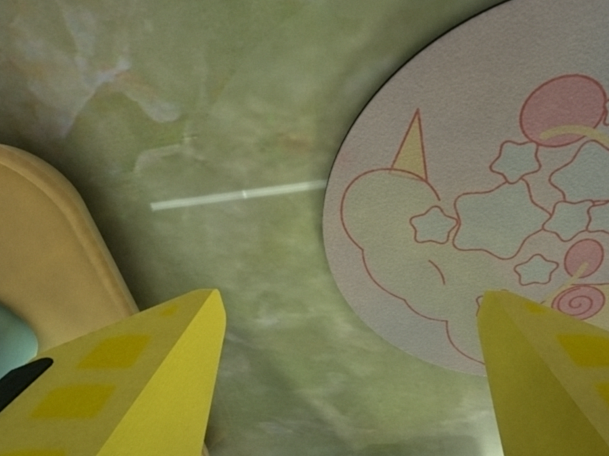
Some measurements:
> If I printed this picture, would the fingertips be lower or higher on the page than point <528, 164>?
lower
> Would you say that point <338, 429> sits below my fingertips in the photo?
yes
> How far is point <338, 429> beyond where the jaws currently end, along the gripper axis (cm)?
approx. 4.2 cm
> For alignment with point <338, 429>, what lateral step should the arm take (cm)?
left: 0.6 cm
